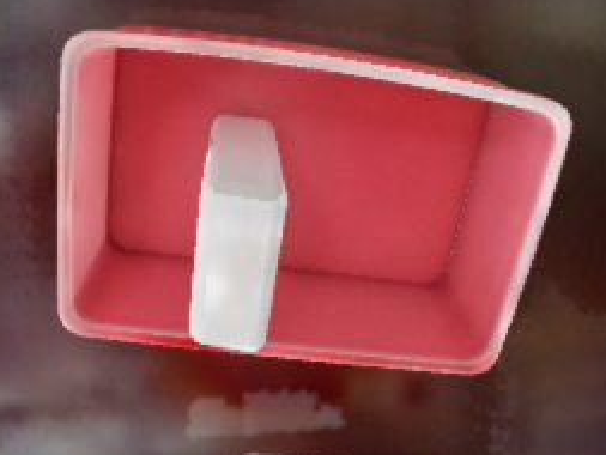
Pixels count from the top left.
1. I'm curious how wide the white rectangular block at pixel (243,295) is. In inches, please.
The white rectangular block at pixel (243,295) is approximately 0.8 inches in width.
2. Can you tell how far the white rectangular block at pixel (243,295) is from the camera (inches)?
The scene depth at the white rectangular block at pixel (243,295) is 6.6 inches.
